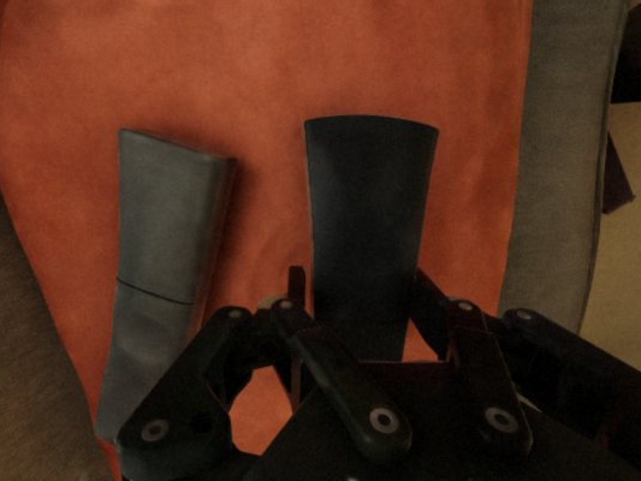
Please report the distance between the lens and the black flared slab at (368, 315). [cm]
14.8 cm
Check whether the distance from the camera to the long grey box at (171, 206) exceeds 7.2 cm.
yes
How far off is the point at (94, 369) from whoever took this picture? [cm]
20.7 cm
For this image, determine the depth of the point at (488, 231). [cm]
22.8 cm
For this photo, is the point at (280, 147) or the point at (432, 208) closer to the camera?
the point at (280, 147)
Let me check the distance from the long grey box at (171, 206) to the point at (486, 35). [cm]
17.9 cm
